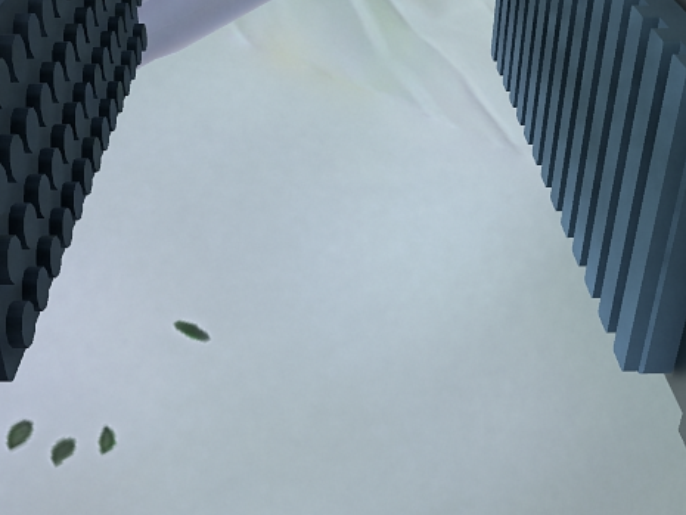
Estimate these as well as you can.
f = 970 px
Along the viewing direction, how far away is point (x=71, y=139)?
[A] 1.8 in
[B] 3.0 in
[C] 5.1 in
[B]
What's the camera's distance to point (x=71, y=30)?
[A] 5.9 in
[B] 3.1 in
[B]
What depth does the camera see point (x=87, y=64) at?
[A] 1.5 in
[B] 2.2 in
[C] 3.4 in
[C]
Hey, which is nearer the camera, point (x=680, y=70) or point (x=83, y=176)?
[A] point (x=83, y=176)
[B] point (x=680, y=70)
[B]
Depth to point (x=528, y=127), please.
[A] 3.7 in
[B] 2.6 in
[C] 1.8 in
[D] 1.2 in
[A]
How long would a straight line from point (x=87, y=64) to point (x=680, y=70) be?
[A] 2.1 in
[B] 0.4 in
[C] 0.9 in
[A]
